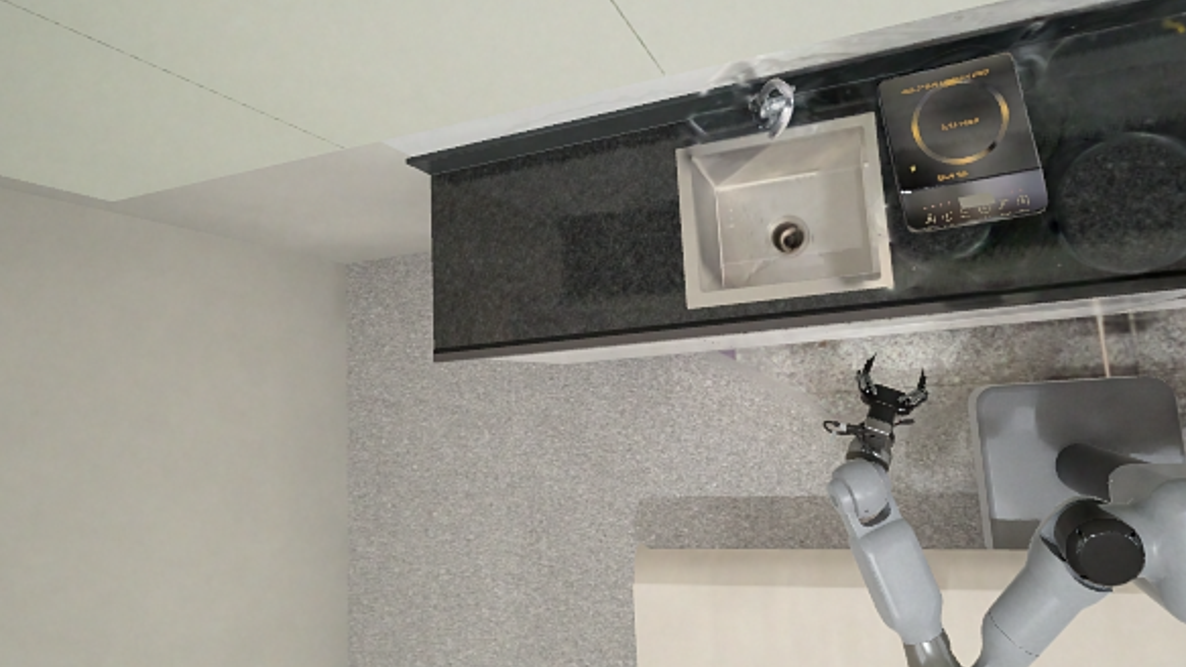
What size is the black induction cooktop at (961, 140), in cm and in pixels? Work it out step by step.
Real span ≈ 32.9 cm
Edge pixels: (945, 67), (979, 223)
Span in the image = sqrt((979 - 945)^2 + (223 - 67)^2) = 160 px
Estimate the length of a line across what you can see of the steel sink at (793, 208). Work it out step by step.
Real span ≈ 45.3 cm
Edge pixels: (681, 221), (882, 199)
Span in the image = sqrt((882 - 681)^2 + (221 - 199)^2) = 202 px
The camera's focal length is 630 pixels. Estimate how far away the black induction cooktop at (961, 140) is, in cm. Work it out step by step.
Distance = focal length * real span / span in the image = 630 * 32.9 / 160 = 129.5 cm
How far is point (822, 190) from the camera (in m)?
1.648
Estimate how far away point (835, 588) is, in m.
1.489
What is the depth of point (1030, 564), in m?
0.958
